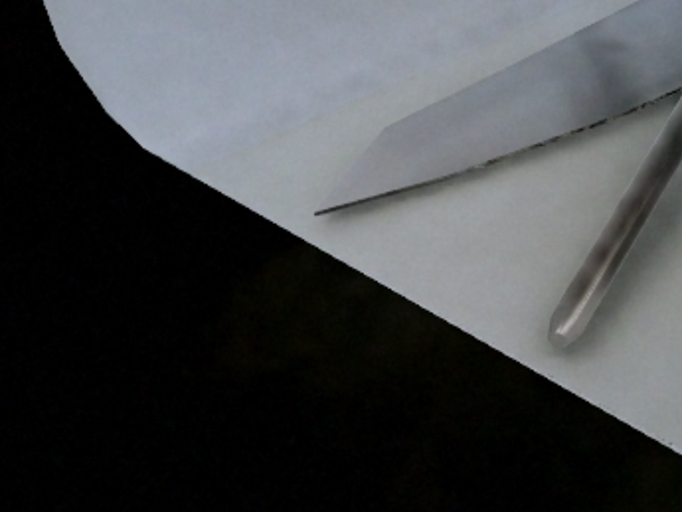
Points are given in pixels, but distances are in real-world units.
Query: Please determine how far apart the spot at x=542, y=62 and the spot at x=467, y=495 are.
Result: approx. 15.0 centimetres
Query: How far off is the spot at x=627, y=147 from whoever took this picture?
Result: approx. 23.7 centimetres
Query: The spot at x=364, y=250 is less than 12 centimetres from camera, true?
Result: no
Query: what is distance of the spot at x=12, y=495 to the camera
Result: approx. 19.3 centimetres
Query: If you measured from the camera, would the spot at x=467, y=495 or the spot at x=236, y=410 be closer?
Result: the spot at x=467, y=495
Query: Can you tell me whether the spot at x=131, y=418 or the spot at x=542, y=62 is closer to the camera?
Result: the spot at x=131, y=418
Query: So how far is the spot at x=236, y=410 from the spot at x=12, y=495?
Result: approx. 4.7 centimetres
